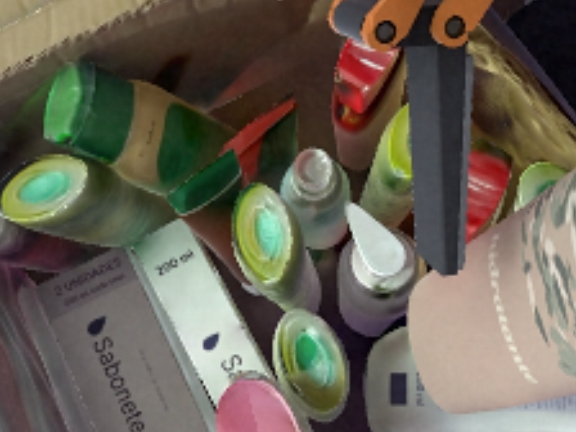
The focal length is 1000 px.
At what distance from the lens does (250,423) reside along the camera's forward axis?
1.287 ft

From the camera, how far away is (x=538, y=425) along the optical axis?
44.7 cm

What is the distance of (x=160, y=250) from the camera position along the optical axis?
1.966 ft

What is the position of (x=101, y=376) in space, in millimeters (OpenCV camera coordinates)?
(-108, 93, 578)

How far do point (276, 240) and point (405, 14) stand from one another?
22.8cm

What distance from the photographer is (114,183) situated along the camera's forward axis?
0.513 meters

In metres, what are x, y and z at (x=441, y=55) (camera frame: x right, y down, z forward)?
(0.040, -0.042, 0.263)

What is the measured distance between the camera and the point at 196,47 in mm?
571

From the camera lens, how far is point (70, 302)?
589mm

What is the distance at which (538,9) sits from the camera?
1.343m

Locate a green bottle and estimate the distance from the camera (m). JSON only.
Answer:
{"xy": [39, 186], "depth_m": 0.484}

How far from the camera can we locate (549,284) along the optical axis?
278 millimetres
